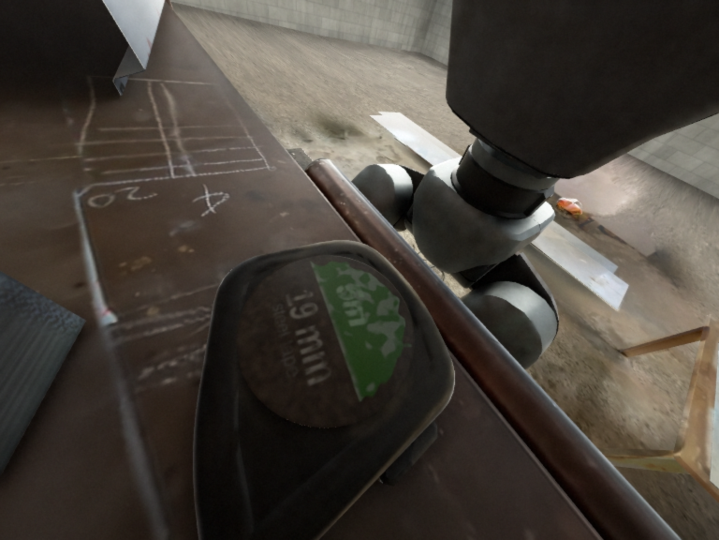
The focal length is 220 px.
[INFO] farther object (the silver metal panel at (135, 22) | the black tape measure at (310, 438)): silver metal panel
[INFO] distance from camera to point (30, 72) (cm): 18
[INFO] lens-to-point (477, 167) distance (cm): 20
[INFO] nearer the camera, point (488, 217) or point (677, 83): point (677, 83)
